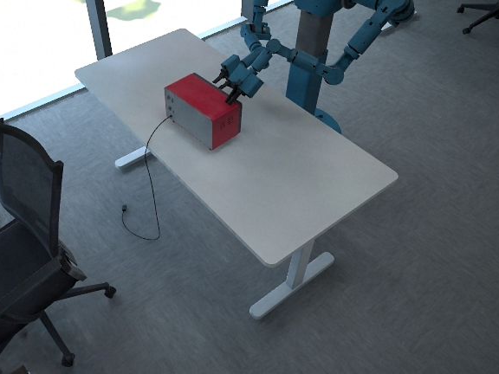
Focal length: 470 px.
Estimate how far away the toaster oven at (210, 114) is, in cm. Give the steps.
Real size ≈ 38.8 cm
Opposite edges: (169, 84), (236, 134)
Size in pixels = √((236 − 169)² + (134 − 84)²) = 84 px
Depth = focal length × real size / size in pixels = 470 × 38.8 / 84 = 217.1 cm
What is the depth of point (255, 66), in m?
1.98
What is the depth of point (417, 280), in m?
2.49
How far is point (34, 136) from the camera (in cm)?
334.0
